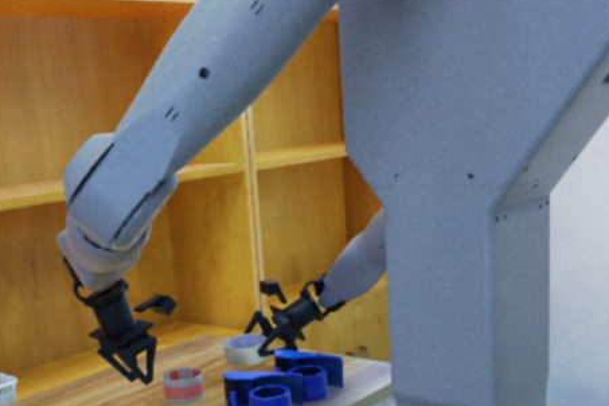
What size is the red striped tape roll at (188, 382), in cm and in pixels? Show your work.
True size ≈ 7.7 cm
Edge pixels: (162, 387), (202, 383)
Size in the image = √((202 − 162)² + (387 − 383)²) = 40 px
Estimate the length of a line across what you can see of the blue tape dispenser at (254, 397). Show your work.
True size ≈ 13.8 cm
Edge pixels: (226, 397), (302, 397)
Size in the image = 302 − 226 = 76 px
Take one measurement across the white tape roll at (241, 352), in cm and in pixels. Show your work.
True size ≈ 7.3 cm
Edge pixels: (224, 352), (259, 348)
Size in the image = √((259 − 224)² + (352 − 348)²) = 35 px
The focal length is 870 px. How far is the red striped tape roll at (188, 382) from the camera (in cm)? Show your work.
Distance from the camera = focal length × true size / size in the image = 870 × 7.7 / 40 = 167.5 cm
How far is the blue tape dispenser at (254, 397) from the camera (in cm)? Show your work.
Distance from the camera = focal length × true size / size in the image = 870 × 13.8 / 76 = 158.0 cm
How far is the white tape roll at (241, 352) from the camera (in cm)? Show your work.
Distance from the camera = focal length × true size / size in the image = 870 × 7.3 / 35 = 181.5 cm
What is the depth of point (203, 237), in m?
2.334
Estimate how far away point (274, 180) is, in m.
2.732
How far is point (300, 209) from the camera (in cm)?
284.2
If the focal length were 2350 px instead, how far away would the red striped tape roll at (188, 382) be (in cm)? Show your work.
Distance from the camera = focal length × true size / size in the image = 2350 × 7.7 / 40 = 452.4 cm
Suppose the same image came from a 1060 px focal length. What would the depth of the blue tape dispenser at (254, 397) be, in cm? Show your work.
Distance from the camera = focal length × true size / size in the image = 1060 × 13.8 / 76 = 192.5 cm
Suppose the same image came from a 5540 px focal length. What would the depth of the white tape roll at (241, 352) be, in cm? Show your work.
Distance from the camera = focal length × true size / size in the image = 5540 × 7.3 / 35 = 1155.5 cm
